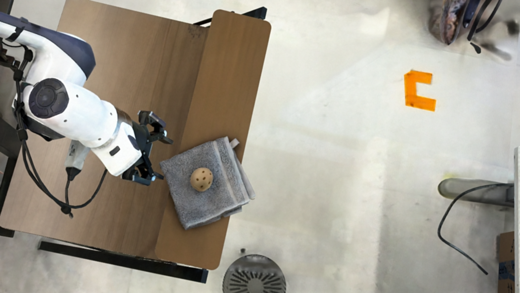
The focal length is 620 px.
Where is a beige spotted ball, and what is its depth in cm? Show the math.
Position in the image: (204, 177)
Edge pixels: (201, 167), (201, 191)
Span in the image = 191 - 167 = 24 px
Actual span ≈ 5.3 cm
Distance = focal length × actual span / span in the image = 620 × 5.3 / 24 = 136.9 cm
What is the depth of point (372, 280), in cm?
227.6
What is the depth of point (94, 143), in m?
1.070
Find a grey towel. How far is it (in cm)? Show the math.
Position in the image: (230, 178)
Edge pixels: (171, 196), (243, 169)
Span in the image = √((243 - 171)² + (196 - 169)²) = 77 px
Actual span ≈ 18.1 cm
Distance = focal length × actual span / span in the image = 620 × 18.1 / 77 = 145.7 cm
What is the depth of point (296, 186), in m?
2.320
